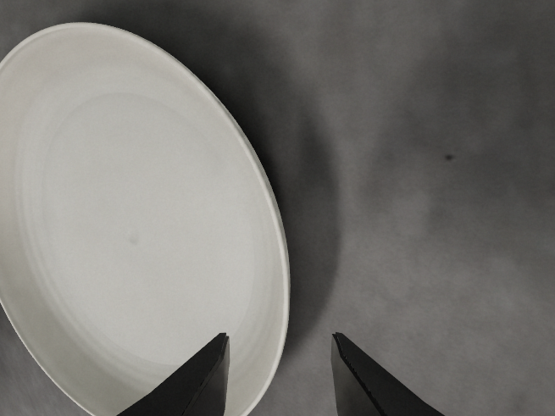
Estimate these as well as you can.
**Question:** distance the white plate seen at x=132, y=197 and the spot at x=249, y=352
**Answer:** 9.3 cm

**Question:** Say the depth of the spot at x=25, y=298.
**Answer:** 24.4 cm

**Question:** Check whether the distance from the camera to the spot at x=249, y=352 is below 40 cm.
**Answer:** yes

